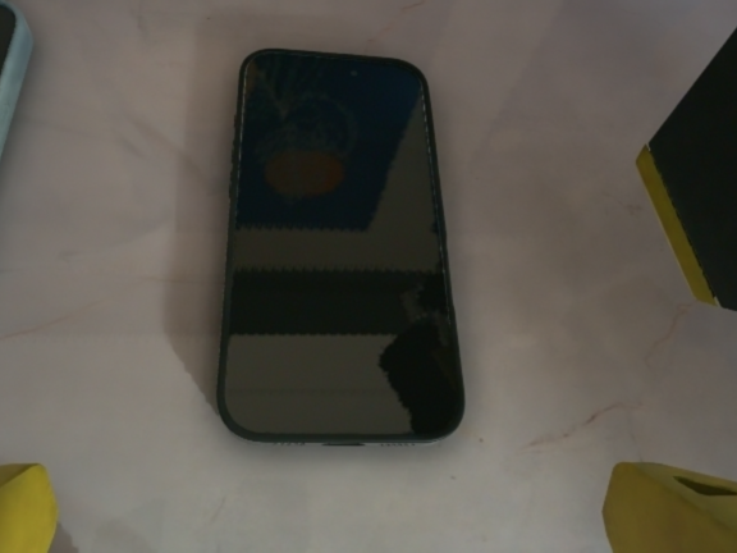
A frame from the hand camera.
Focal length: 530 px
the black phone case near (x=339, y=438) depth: 5.8 in
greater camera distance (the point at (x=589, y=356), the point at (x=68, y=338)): the point at (x=589, y=356)
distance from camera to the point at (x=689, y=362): 7.6 in
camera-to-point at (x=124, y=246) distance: 6.7 in
